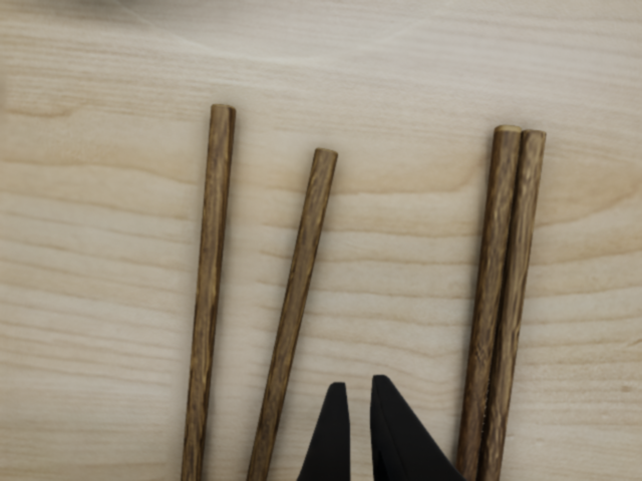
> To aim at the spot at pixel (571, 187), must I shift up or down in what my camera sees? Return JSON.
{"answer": "up"}
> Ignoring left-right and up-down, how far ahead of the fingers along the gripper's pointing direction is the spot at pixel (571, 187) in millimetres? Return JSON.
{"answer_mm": 64}
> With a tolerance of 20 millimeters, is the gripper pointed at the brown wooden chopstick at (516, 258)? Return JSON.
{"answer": false}
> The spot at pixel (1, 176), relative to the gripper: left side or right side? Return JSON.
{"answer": "left"}
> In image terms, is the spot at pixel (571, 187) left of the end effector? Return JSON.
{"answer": false}
